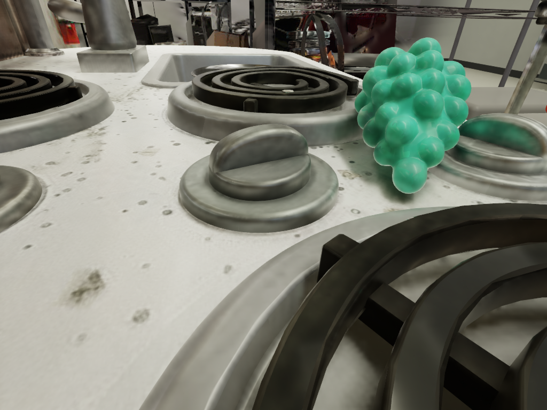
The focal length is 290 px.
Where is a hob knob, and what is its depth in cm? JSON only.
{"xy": [262, 171], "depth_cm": 8.9}
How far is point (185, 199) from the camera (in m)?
0.089
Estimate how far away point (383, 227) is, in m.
0.065
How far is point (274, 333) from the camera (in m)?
0.047
